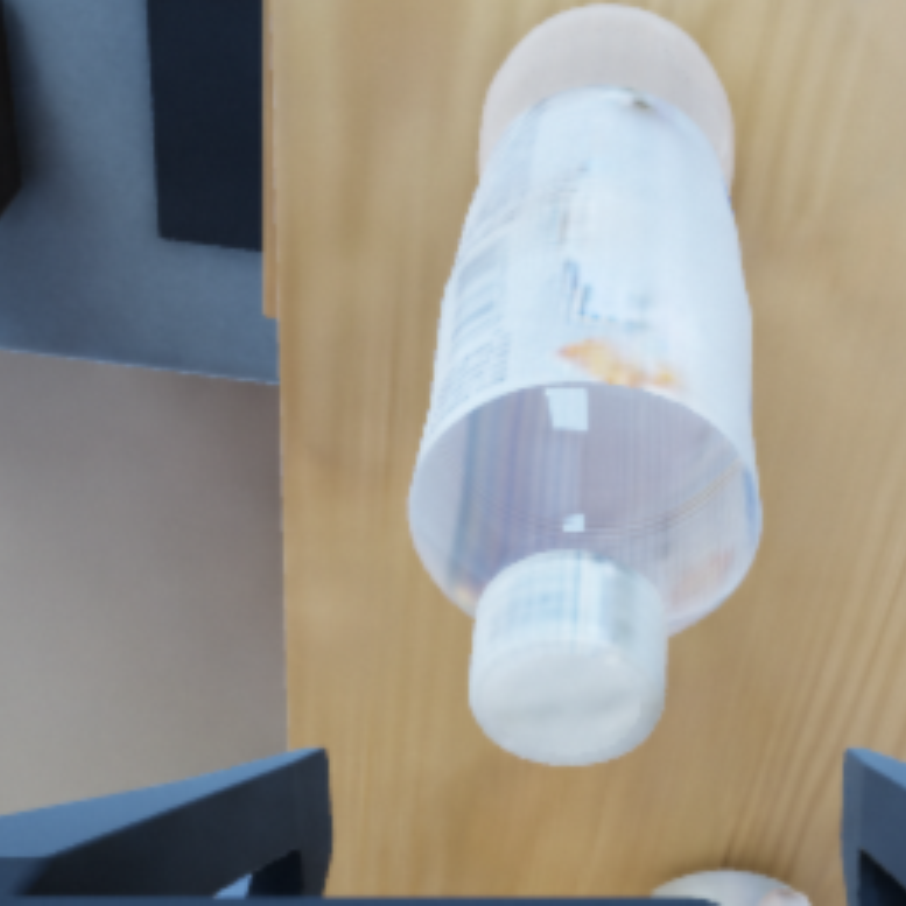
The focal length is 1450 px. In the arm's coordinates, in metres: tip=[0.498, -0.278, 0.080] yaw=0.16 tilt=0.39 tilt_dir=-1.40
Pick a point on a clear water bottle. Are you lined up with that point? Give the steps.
Clear water bottle: pixel (624, 257)
Going straight down, the gripper lands at: (599, 512)
Gap right in the image ≈ 0.003 m
Gap up in the image ≈ 0.014 m
Image right, in the arm's axes = (cos(yaw), sin(yaw)) = (cos(0.16), sin(0.16)) = (0.987, 0.159)
Image up, in the arm's axes = (-sin(yaw), cos(yaw)) = (-0.159, 0.987)
Move = gap right × image right + gap up × image up = 0.003 × (0.987, 0.159) + 0.014 × (-0.159, 0.987) = (0.001, 0.014) m
Target = tip + move = (0.498, -0.278) + (0.001, 0.014) = (0.499, -0.264) m
Length of the move = √(0.001² + 0.014²) = 0.014 m
Lined up (within 0.02 m)? 0.014 < 0.02, so yes
